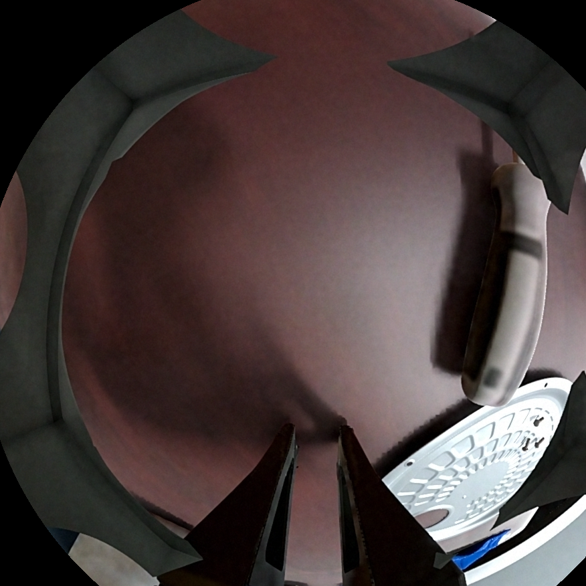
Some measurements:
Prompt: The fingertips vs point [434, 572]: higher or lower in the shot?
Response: Higher

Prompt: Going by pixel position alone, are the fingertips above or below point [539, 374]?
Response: Below

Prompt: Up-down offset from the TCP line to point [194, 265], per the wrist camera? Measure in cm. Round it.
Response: Up by 7 cm

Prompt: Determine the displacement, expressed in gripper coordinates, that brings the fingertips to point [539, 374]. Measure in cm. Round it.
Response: Right by 12 cm, up by 2 cm and forward by 1 cm

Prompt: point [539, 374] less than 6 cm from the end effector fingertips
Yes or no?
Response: No

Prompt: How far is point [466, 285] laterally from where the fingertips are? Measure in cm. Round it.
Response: Right by 6 cm

